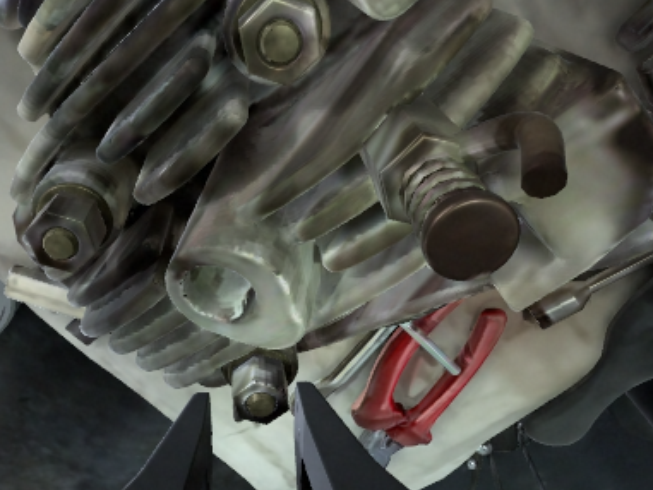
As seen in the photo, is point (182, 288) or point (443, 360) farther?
point (443, 360)

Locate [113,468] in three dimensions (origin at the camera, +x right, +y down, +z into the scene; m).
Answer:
(-0.335, 0.352, 0.853)

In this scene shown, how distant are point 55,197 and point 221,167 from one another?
30 millimetres

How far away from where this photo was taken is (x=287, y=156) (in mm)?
98

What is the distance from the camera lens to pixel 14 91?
29.1 centimetres

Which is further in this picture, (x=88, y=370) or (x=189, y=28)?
(x=88, y=370)

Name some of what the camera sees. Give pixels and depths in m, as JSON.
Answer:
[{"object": "hex nut", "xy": [263, 376], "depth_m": 0.115}]

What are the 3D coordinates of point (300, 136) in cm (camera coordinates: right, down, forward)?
(-0.5, -1.8, 10.2)

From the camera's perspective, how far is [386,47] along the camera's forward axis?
0.349ft

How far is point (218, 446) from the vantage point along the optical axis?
0.426m

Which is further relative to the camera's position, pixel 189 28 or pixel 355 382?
pixel 355 382

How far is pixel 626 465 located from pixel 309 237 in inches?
41.18

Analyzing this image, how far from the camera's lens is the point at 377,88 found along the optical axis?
3.73 inches

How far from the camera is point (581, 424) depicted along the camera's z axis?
44.5 cm

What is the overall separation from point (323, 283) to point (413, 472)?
40.9 centimetres

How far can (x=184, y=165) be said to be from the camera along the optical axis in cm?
9.0

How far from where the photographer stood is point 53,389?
30.28 inches

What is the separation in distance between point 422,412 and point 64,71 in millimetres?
365
